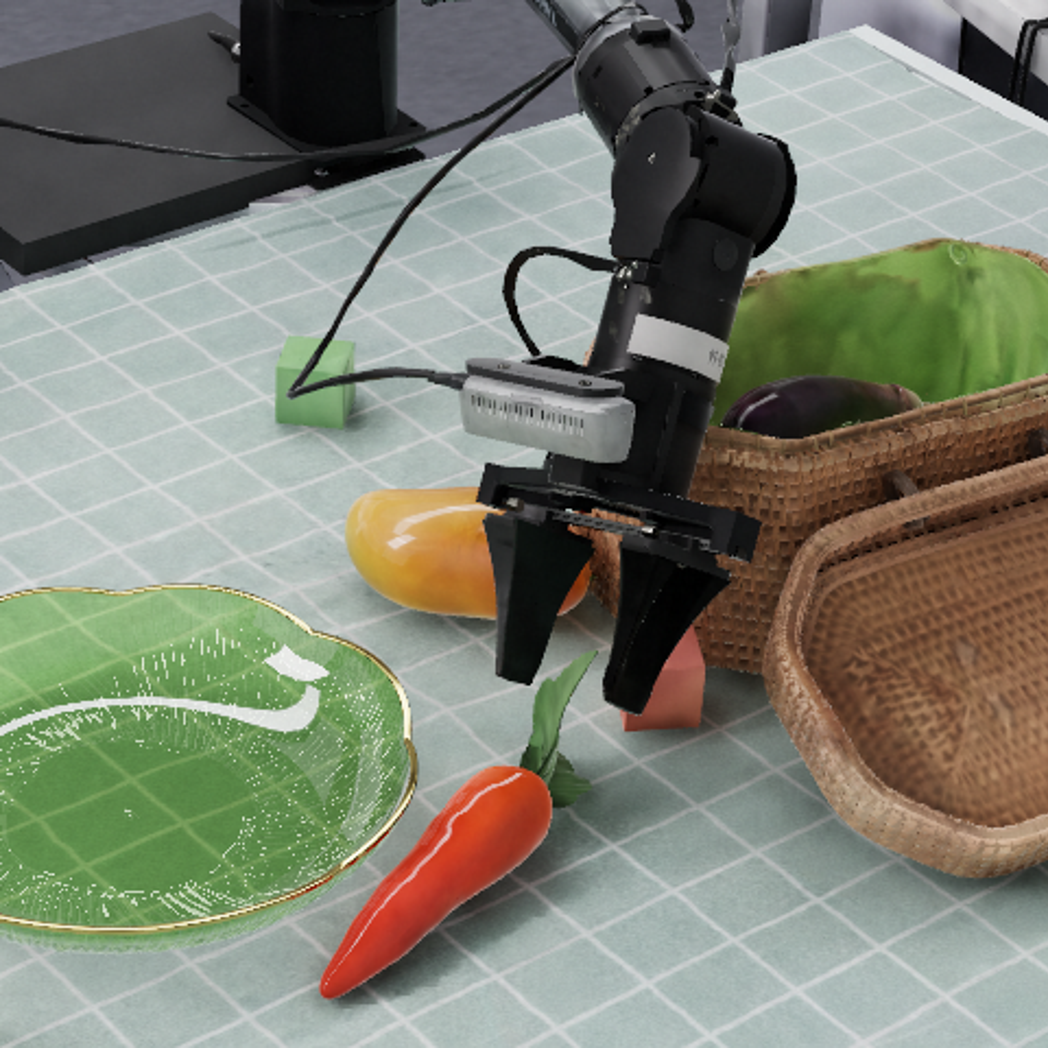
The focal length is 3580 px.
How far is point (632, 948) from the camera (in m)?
1.484
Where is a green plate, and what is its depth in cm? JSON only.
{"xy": [173, 710], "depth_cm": 159.1}
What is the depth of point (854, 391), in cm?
168.8
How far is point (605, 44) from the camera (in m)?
1.606
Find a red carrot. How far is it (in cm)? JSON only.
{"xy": [494, 846], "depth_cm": 149.1}
